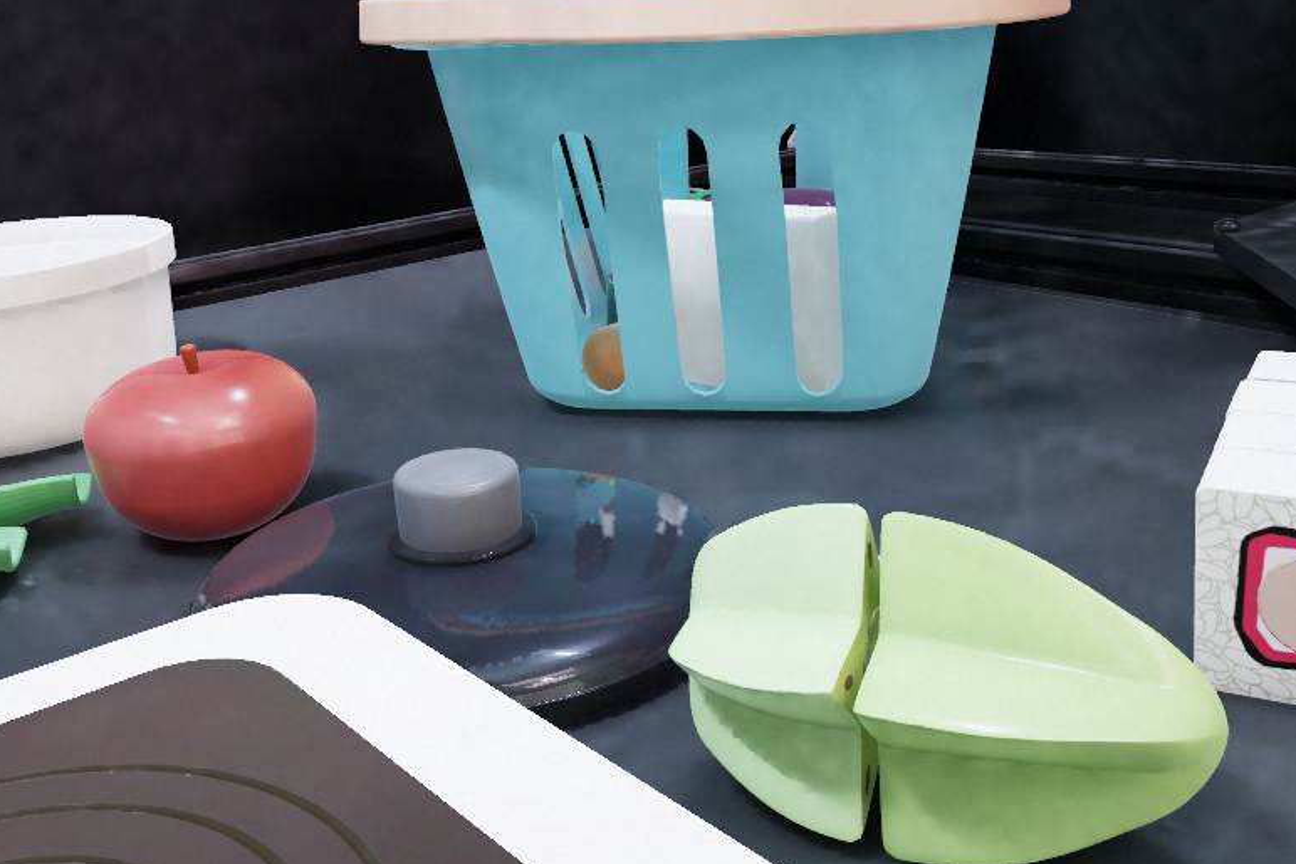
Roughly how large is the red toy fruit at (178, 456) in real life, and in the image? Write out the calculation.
Real size ≈ 5.4 cm
Opposite edges: (103, 494), (311, 390)
Size in pixels = sqrt((311 - 103)^2 + (494 - 390)^2) = 233 px
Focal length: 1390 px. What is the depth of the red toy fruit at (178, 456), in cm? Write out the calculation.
Depth = focal length * real size / size in pixels = 1390 * 5.4 / 233 = 32.2 cm
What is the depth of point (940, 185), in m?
0.37
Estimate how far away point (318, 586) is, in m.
0.28
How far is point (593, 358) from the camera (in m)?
0.41
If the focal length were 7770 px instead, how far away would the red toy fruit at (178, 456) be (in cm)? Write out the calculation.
Depth = focal length * real size / size in pixels = 7770 * 5.4 / 233 = 180.1 cm
